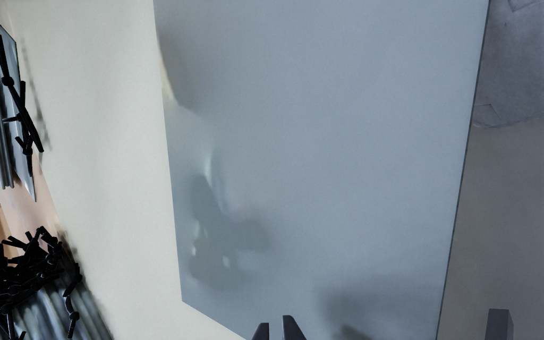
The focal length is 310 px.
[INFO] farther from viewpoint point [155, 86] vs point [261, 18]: point [155, 86]
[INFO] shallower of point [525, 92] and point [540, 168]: point [525, 92]
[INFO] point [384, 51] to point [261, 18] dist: 46 mm
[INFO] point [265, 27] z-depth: 109 mm
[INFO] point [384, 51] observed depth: 87 mm
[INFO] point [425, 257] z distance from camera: 93 mm
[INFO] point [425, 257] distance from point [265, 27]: 92 mm
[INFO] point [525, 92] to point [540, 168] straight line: 296 mm
